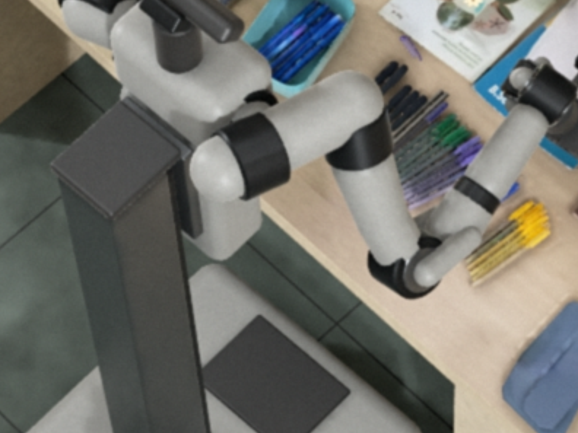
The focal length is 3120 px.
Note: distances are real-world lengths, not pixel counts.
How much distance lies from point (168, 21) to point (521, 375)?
2.754 feet

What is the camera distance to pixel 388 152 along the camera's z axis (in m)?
3.86

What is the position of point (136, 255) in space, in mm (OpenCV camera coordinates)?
(-195, 50, 3987)

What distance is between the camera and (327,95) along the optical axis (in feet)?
12.49

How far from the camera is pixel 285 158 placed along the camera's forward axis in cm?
378.2

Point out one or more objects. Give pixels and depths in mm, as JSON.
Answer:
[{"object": "blue pouch", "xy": [539, 373], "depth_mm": 4244}]

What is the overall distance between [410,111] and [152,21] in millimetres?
782

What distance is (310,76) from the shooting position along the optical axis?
4.43m

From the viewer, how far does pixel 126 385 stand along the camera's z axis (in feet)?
14.29

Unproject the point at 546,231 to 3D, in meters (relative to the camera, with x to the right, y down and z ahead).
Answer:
(0.360, 0.020, 4.348)

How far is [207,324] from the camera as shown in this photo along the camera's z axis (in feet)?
16.10

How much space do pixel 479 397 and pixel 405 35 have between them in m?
0.58

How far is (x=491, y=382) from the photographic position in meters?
4.25

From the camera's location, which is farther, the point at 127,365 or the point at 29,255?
the point at 29,255

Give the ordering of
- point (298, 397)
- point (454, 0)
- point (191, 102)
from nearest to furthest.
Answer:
1. point (191, 102)
2. point (454, 0)
3. point (298, 397)

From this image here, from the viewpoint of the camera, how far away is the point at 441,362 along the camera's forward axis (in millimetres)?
4276

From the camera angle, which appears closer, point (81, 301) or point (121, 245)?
point (121, 245)

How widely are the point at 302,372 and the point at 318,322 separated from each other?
284 mm
